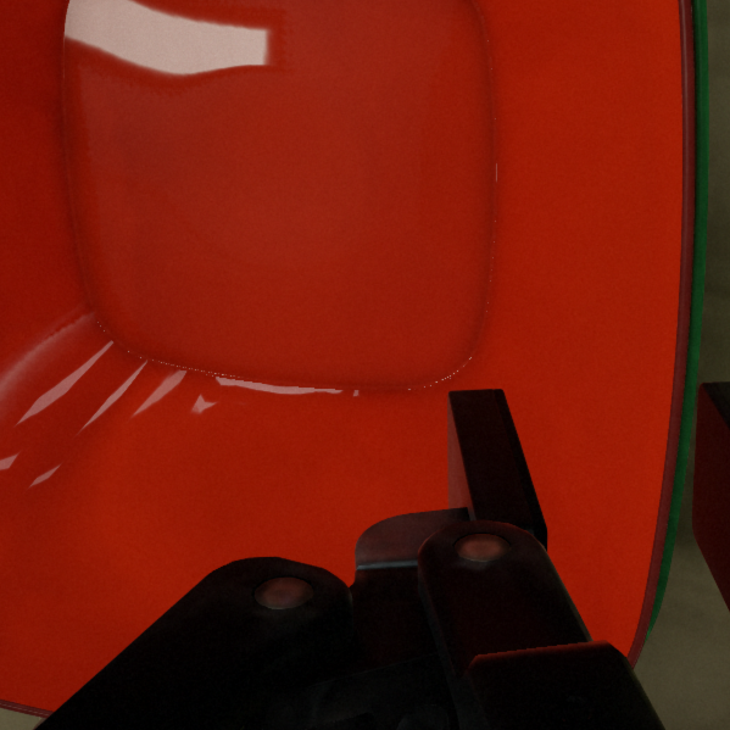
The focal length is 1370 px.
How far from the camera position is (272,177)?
31.6 cm

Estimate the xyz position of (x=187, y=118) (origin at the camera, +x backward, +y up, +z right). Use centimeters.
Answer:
(-31.6, 5.7, -4.1)

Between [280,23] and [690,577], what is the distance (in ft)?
0.550

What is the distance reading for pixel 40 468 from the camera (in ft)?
1.089

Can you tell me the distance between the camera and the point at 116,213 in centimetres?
33.1

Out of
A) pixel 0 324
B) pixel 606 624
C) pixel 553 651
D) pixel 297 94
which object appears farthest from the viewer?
pixel 0 324

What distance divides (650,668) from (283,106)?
0.171 metres

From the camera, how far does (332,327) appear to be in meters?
0.327

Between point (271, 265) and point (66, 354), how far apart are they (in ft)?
0.191

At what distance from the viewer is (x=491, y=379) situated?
12.33 inches

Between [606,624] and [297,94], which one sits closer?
[606,624]

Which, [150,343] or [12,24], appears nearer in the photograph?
[12,24]

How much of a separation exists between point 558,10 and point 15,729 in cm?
28.4

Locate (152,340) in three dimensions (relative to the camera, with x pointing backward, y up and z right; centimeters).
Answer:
(-34.2, 0.6, -5.3)

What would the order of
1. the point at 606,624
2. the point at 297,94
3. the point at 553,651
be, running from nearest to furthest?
the point at 553,651 → the point at 606,624 → the point at 297,94

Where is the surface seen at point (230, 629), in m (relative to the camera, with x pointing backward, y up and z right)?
(-0.115, -0.022, -0.011)

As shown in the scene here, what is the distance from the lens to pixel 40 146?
1.062 feet

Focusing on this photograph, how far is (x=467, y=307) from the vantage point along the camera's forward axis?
31.5 cm

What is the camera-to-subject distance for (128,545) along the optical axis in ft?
1.051

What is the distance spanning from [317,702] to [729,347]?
220 millimetres

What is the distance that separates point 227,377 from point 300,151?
62mm

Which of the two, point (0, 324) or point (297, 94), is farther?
point (0, 324)

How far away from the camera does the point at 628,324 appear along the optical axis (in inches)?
10.00
